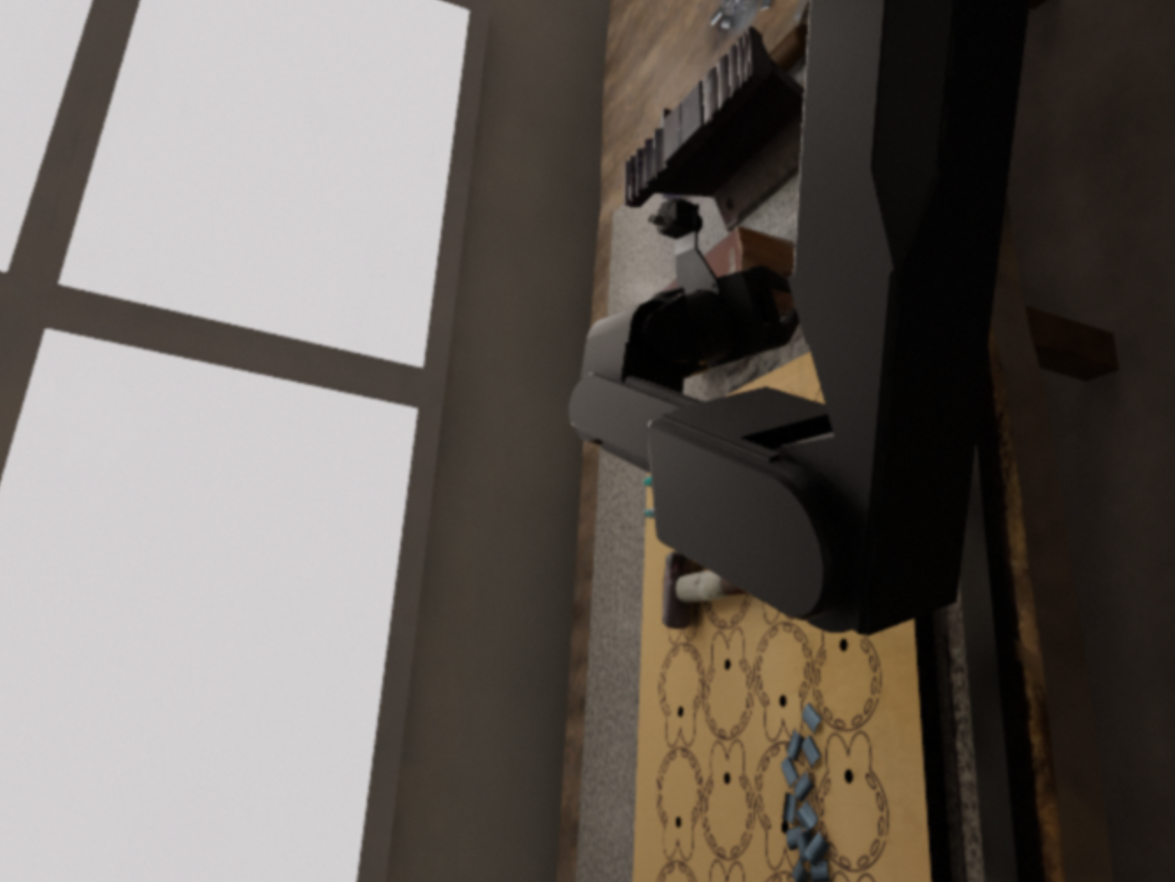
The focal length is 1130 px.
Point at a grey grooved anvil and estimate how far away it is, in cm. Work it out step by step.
Position in the image: (731, 162)
Opposite edges: (678, 104), (774, 194)
Span in the image = √((774 - 678)² + (194 - 104)²) = 132 px
Real span ≈ 13.7 cm
Depth = focal length · real span / span in the image = 1130 · 13.7 / 132 = 117.3 cm
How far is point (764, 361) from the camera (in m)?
1.123
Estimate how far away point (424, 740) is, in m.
1.427
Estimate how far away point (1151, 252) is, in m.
1.919
